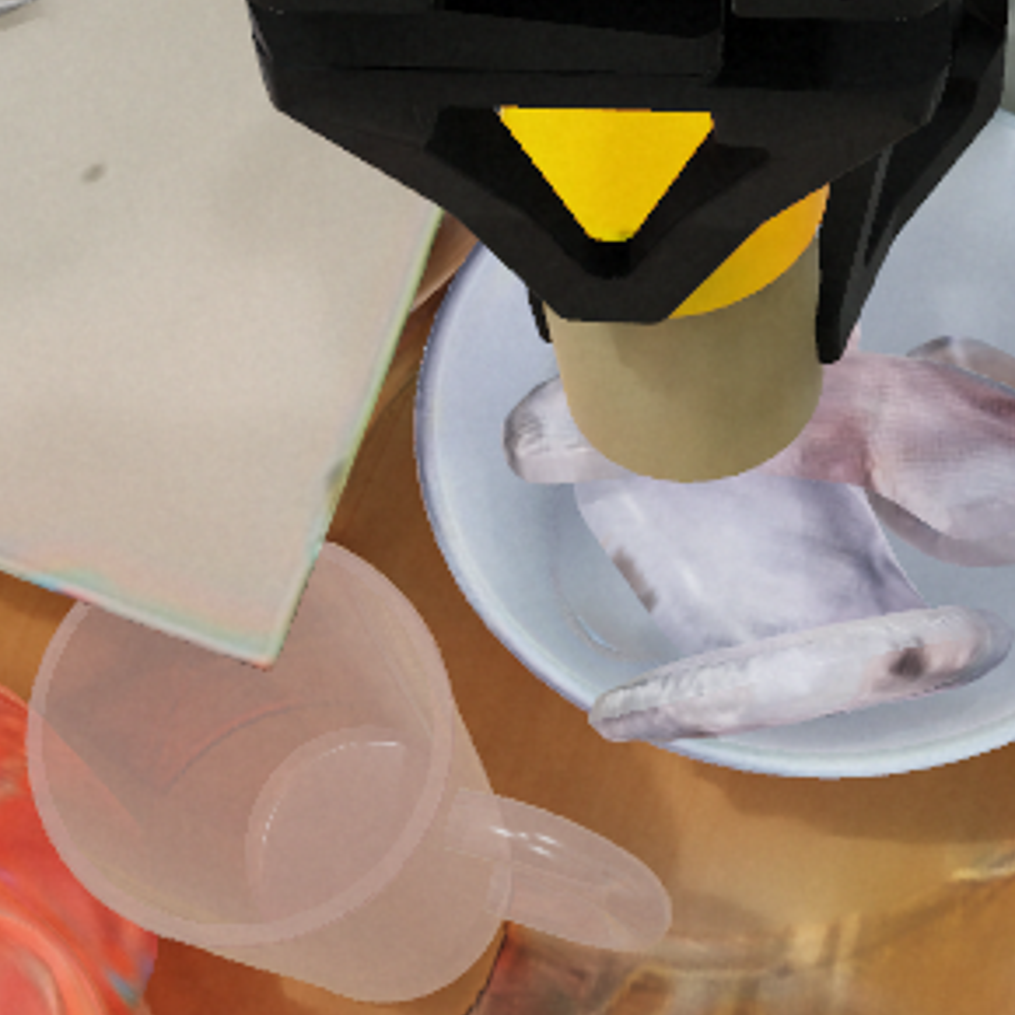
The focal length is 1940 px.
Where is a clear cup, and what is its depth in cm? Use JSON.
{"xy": [211, 775], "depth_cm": 40.2}
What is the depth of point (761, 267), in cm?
25.5
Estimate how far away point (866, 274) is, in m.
0.297
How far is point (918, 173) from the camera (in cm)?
31.4
